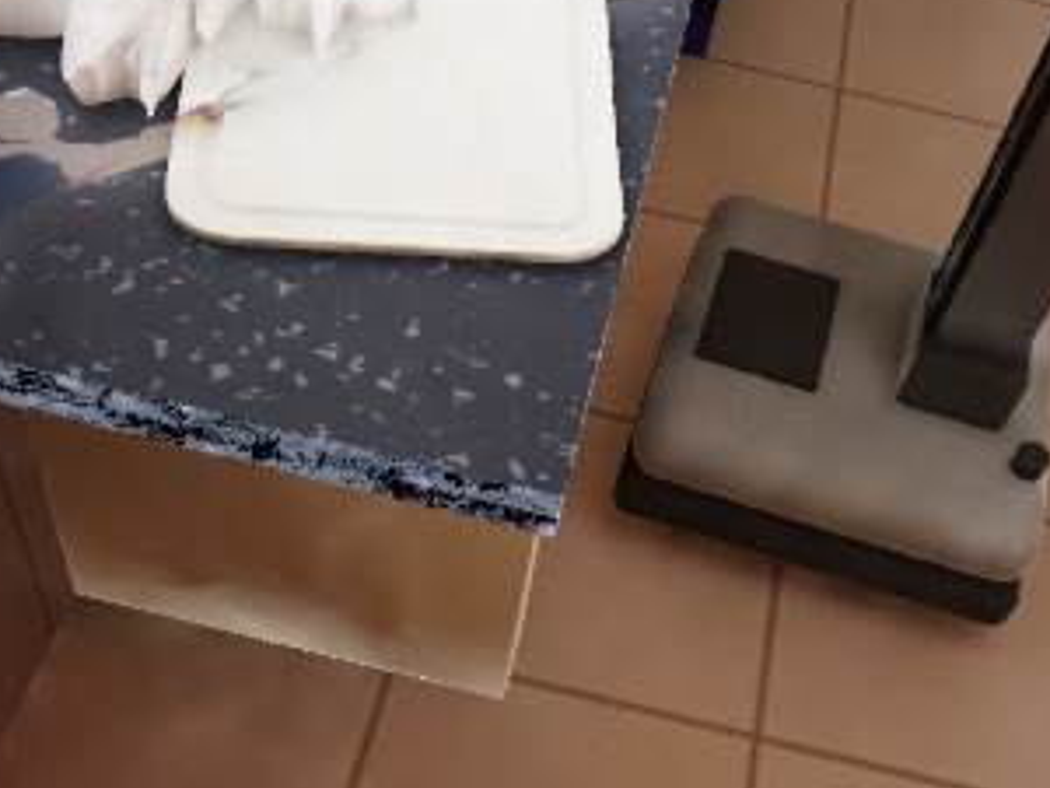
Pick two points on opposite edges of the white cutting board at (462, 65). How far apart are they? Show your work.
Physical size ≈ 21.4 cm
Opposite edges: (189, 51), (611, 74)
Apparent size = sqrt((611 - 189)^2 + (74 - 51)^2) = 423 px
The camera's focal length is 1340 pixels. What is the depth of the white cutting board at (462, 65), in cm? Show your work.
Depth = focal length * physical size / apparent size = 1340 * 21.4 / 423 = 67.8 cm
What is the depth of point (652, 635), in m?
1.57
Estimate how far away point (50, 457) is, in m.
1.30
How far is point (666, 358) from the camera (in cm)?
158.5
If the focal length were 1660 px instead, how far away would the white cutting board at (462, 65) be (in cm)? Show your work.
Depth = focal length * physical size / apparent size = 1660 * 21.4 / 423 = 84.0 cm
